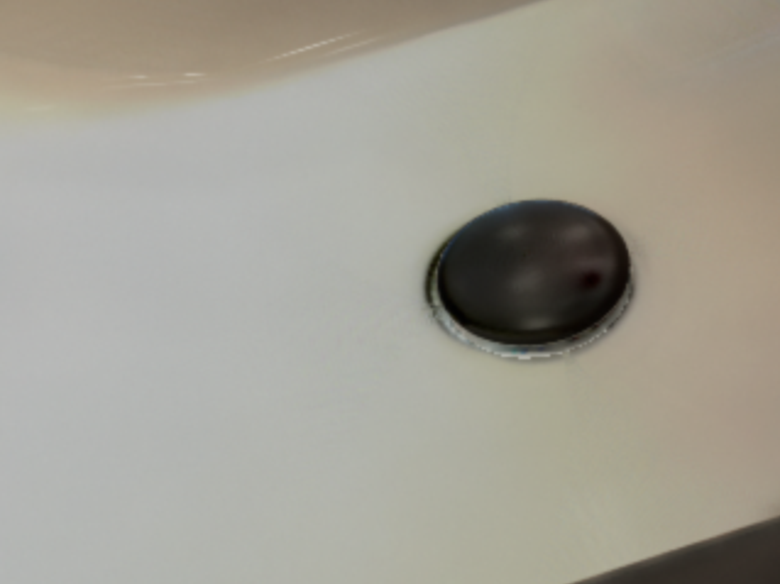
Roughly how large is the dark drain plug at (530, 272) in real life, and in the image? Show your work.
Actual size ≈ 6.8 cm
Opposite edges: (435, 272), (630, 272)
Size in the image = 630 - 435 = 195 px
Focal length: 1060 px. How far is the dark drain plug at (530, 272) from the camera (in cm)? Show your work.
Distance = focal length × actual size / size in the image = 1060 × 6.8 / 195 = 37.0 cm
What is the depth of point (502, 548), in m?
0.298
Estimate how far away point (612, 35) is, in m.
0.464
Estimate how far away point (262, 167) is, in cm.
44.9
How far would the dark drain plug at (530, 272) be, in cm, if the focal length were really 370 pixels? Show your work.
Distance = focal length × actual size / size in the image = 370 × 6.8 / 195 = 12.9 cm
